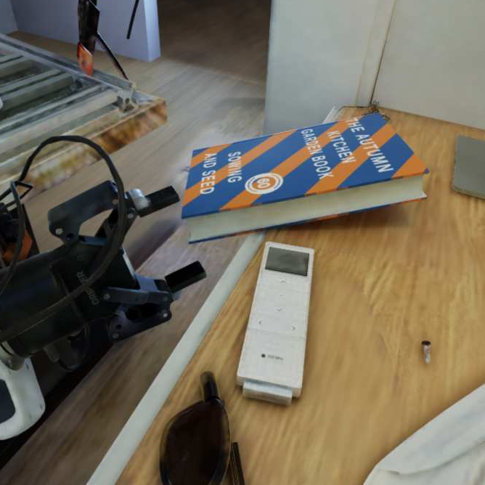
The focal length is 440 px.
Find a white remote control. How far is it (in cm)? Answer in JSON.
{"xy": [278, 287], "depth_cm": 34.5}
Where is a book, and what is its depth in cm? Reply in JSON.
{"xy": [221, 204], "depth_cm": 41.1}
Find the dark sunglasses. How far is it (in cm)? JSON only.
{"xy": [196, 441], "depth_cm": 25.2}
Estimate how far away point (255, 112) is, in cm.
218.9
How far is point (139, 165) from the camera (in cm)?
175.5
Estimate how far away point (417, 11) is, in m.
0.564
